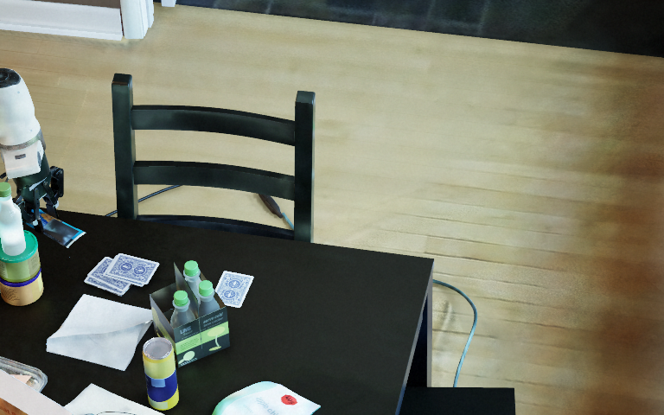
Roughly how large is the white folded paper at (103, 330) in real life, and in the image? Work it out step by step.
Physical size ≈ 15.5 cm
Opposite edges: (64, 321), (140, 340)
Apparent size = sqrt((140 - 64)^2 + (340 - 321)^2) = 78 px
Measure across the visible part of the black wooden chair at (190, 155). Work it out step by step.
Physical size ≈ 40.6 cm
Opposite edges: (114, 148), (314, 167)
Apparent size = sqrt((314 - 114)^2 + (167 - 148)^2) = 201 px
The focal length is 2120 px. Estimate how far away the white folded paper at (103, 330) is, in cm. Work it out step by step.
Depth = focal length * physical size / apparent size = 2120 * 15.5 / 78 = 421.3 cm
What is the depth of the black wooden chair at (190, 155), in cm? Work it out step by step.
Depth = focal length * physical size / apparent size = 2120 * 40.6 / 201 = 428.2 cm
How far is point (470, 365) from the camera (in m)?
4.990
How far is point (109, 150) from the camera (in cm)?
556.1
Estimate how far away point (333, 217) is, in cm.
536.2
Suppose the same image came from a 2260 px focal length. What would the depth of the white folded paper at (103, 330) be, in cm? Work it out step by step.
Depth = focal length * physical size / apparent size = 2260 * 15.5 / 78 = 449.1 cm
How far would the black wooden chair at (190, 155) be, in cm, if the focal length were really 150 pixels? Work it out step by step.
Depth = focal length * physical size / apparent size = 150 * 40.6 / 201 = 30.3 cm
